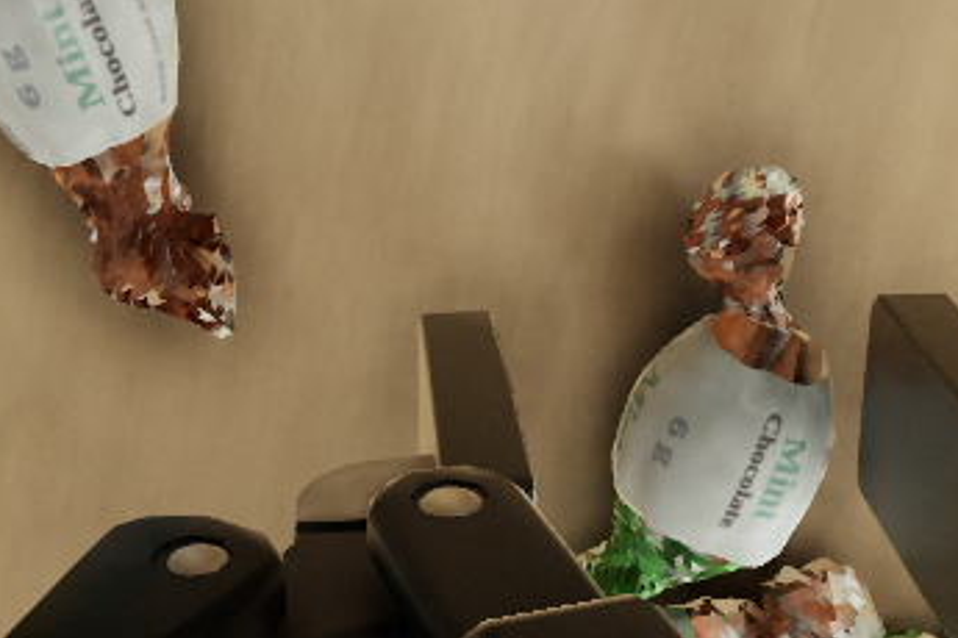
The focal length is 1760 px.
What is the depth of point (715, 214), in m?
0.17
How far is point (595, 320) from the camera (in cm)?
18.3
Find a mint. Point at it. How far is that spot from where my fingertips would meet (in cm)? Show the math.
Where the fingertips would meet: pixel (673, 387), depth ≈ 17.4 cm
Mint: pixel (709, 447), depth ≈ 17.4 cm
Forward = object depth − fingertip depth = 17.4 − 17.4 = 0.0 cm
Right of the fingertips ≈ 0.4 cm
Down from the fingertips ≈ 0.6 cm
Distance = √(forward² + right² + down²) = √(0.0² + 0.4² + 0.6²) = 0.7 cm
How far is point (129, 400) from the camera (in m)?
0.19
